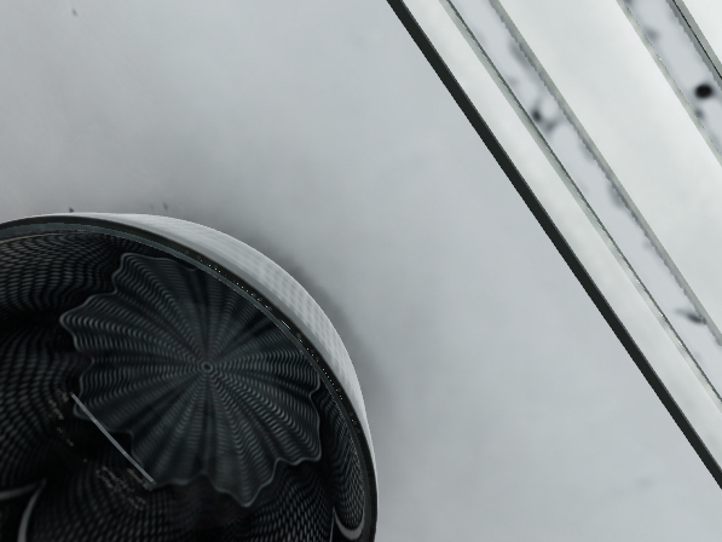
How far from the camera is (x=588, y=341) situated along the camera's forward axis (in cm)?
19.9

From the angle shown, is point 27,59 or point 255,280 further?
point 27,59

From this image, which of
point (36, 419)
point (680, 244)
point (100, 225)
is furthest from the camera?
point (36, 419)

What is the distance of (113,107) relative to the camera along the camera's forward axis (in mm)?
204

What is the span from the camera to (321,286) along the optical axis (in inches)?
8.28

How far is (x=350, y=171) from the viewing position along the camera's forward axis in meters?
0.196

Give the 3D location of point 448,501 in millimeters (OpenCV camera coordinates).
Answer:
(25, 66, 227)

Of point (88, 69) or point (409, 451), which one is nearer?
point (88, 69)

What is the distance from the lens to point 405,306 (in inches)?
8.15

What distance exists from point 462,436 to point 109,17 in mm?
141

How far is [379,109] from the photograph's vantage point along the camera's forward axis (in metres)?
0.189

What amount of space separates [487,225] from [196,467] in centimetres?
10.5

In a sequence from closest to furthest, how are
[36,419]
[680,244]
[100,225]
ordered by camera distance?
1. [100,225]
2. [680,244]
3. [36,419]

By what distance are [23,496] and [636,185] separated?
0.172 m

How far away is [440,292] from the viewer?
0.203 meters

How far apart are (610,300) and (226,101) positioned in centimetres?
10.6

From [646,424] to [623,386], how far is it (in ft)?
0.041

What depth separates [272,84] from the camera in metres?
0.192

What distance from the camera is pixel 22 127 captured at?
8.37 inches

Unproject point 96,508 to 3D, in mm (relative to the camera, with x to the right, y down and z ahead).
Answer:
(-72, 65, 214)

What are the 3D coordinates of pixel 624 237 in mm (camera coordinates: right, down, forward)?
(64, -8, 196)

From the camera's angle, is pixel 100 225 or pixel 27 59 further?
pixel 27 59

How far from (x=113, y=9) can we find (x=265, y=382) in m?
0.100
